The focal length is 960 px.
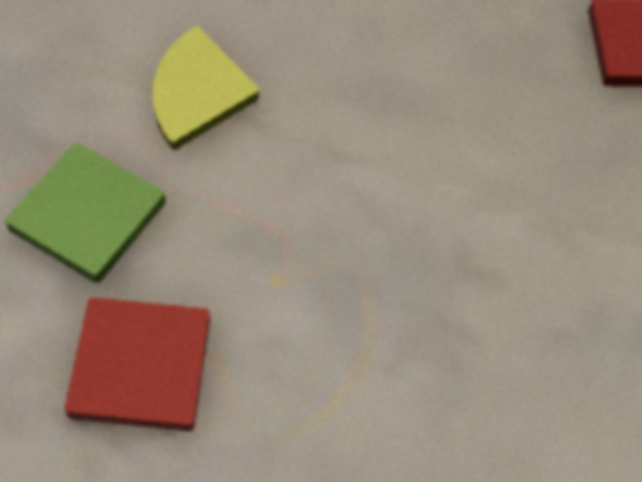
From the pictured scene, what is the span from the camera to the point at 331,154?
226 millimetres

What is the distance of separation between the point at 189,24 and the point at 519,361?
117 mm

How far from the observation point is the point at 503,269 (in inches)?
8.38

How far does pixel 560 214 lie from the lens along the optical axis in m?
0.221

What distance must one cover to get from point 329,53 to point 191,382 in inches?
3.73

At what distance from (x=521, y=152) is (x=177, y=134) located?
0.080m

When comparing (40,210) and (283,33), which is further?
(283,33)

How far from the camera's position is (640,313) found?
0.687 feet

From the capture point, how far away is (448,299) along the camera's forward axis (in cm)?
20.8

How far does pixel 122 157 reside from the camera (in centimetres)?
22.2

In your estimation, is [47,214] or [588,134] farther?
[588,134]

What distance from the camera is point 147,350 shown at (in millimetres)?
194

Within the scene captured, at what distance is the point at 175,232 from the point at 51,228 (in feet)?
0.088

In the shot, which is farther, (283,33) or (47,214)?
(283,33)

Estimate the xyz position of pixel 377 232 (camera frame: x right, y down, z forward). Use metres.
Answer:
(0.012, -0.002, 0.216)

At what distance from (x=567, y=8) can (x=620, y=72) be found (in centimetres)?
2.6

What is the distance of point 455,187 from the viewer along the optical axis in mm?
223

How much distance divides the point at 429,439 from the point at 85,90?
11.6cm

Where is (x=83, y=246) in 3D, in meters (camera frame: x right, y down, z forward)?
(-0.051, 0.001, 0.205)

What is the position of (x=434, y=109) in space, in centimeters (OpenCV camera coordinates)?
(2.7, -3.2, 23.5)

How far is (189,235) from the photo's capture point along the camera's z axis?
213 mm
